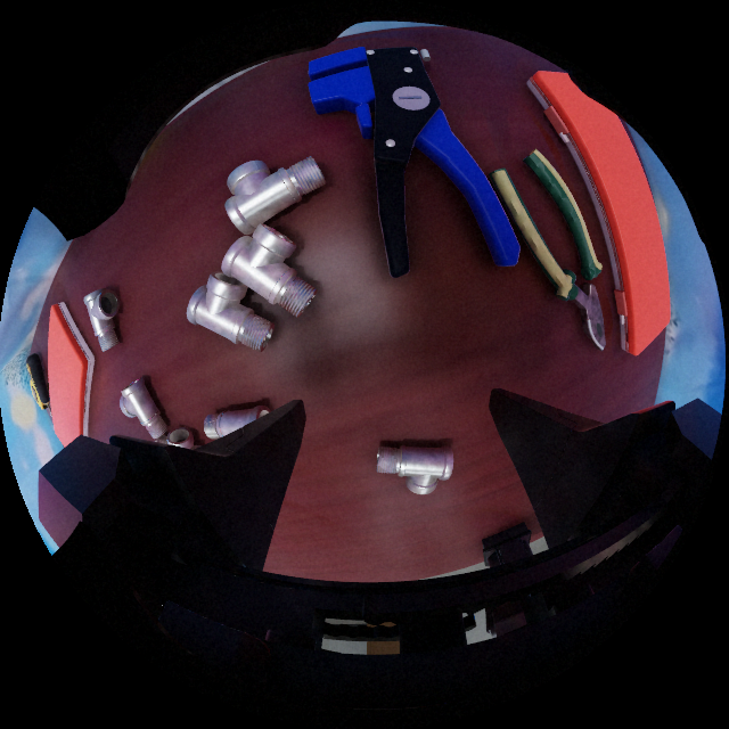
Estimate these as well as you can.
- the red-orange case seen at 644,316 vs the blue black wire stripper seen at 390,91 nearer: the blue black wire stripper
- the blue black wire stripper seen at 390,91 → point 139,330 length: 24.8 centimeters
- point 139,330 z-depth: 15.2 centimeters
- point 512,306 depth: 14.3 centimeters
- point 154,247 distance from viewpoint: 12.9 centimeters
